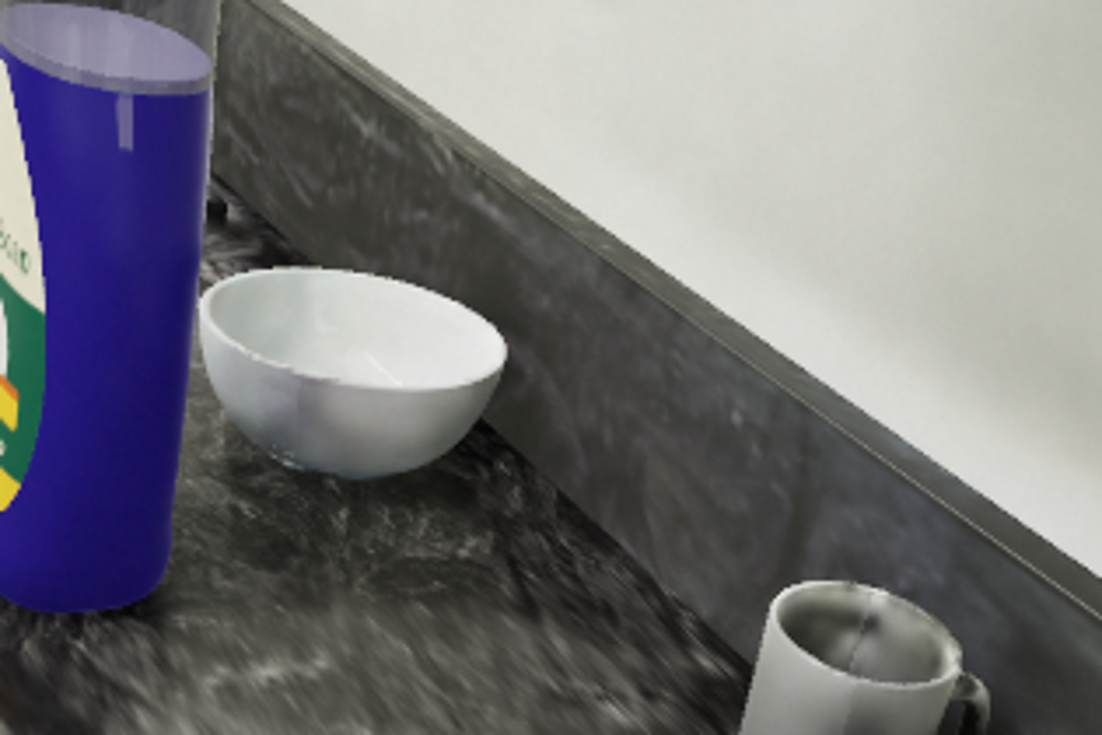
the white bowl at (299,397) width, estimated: 4.3 inches
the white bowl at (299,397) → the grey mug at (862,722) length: 11.2 inches
